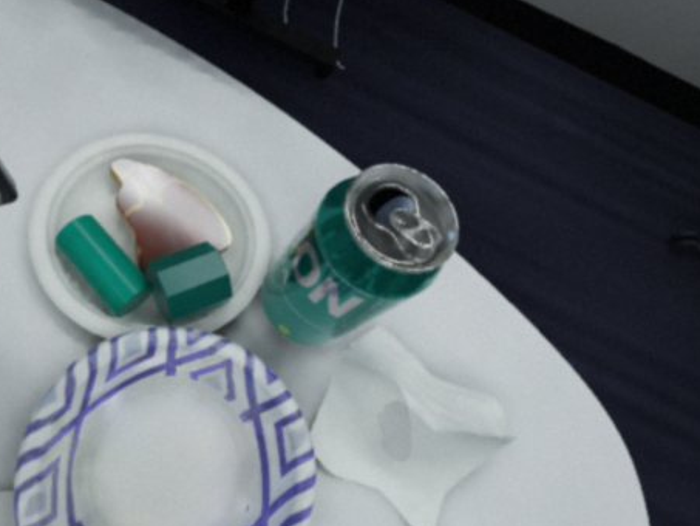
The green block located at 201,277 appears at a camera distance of twenty-six centimetres.
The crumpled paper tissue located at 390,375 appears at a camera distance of thirty centimetres.
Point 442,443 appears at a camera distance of thirty-three centimetres.
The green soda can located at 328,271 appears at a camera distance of twenty-three centimetres.
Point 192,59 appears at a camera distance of thirty-seven centimetres.
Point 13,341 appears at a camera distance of twenty-three centimetres.
